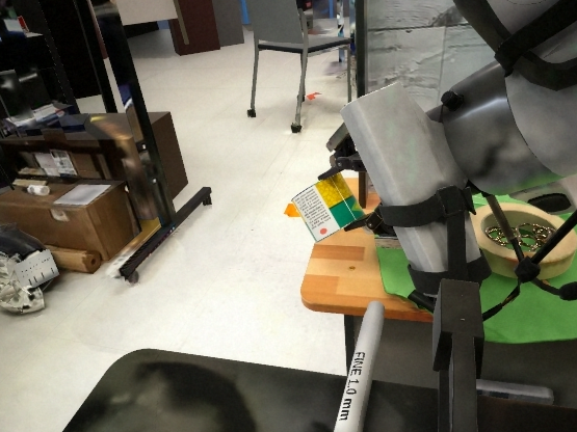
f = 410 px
(1) How much distance separates the camera from the marker at (361, 367), in meters? Reply in plain English.
Solution: Roughly 0.19 meters from the viewpoint.
(2) Guess how far pixel (332, 360) is from the lens. (Unit: meters) Reply in plain English.
Solution: Looks like 1.07 meters.
(3) For my depth test, please say which of the tin at (321, 207) and pixel (258, 172) is the farther object. Reply in plain English.
Solution: Pixel (258, 172) is the farther one.
(4) Let me know how far beyond pixel (477, 92) pixel (185, 287) sits along the viewing direction. (Unit: meters) Reply in plain English.
Solution: by 1.13 meters
(5) Which object, pixel (206, 158) or pixel (208, 251), has more distance to the camera? Reply in plain English.
Solution: Pixel (206, 158) is deeper.
